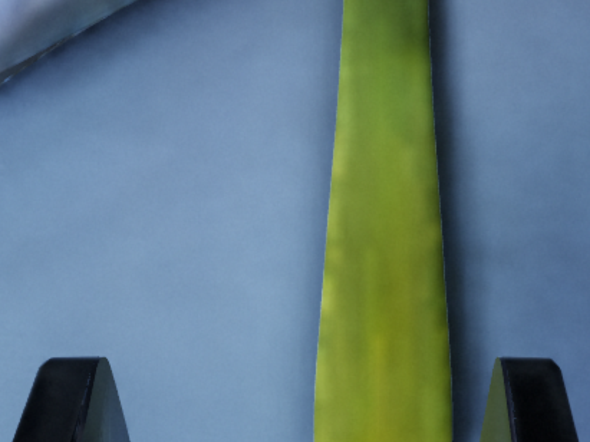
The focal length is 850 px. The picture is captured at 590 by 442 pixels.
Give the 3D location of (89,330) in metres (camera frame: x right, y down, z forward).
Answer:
(-0.036, 0.019, 0.150)

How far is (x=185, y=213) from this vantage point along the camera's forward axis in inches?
5.77

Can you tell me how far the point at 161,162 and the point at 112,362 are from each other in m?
0.04

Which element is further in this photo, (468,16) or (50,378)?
(468,16)

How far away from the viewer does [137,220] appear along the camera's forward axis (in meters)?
0.15

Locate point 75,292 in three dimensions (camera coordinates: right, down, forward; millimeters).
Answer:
(-38, 12, 150)

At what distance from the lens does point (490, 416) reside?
9.6 cm

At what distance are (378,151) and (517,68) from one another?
28 millimetres

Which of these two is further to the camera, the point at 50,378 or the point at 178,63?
the point at 178,63

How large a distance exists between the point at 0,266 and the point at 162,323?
3.0cm

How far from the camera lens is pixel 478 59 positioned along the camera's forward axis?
5.50 inches

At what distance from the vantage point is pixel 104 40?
144mm

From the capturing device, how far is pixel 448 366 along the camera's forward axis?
13.9cm

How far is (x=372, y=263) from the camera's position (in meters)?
0.14

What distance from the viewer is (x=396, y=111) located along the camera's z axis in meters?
0.14

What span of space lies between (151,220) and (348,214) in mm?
35

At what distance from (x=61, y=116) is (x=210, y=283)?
1.47 inches

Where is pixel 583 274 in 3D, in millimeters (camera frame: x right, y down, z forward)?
(49, 9, 143)

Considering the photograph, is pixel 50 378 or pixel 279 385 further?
pixel 279 385

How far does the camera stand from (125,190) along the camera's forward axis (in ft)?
0.48
